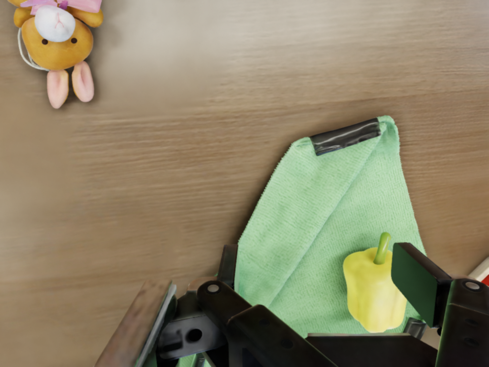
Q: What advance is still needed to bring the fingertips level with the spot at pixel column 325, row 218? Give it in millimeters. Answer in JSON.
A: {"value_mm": 68}
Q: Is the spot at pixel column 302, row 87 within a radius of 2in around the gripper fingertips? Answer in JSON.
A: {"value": false}
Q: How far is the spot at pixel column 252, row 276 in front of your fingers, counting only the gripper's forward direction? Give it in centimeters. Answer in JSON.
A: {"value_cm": 6.1}
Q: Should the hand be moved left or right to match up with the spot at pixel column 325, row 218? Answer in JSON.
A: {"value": "right"}
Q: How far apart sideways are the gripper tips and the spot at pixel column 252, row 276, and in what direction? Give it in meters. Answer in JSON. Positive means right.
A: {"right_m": -0.032}
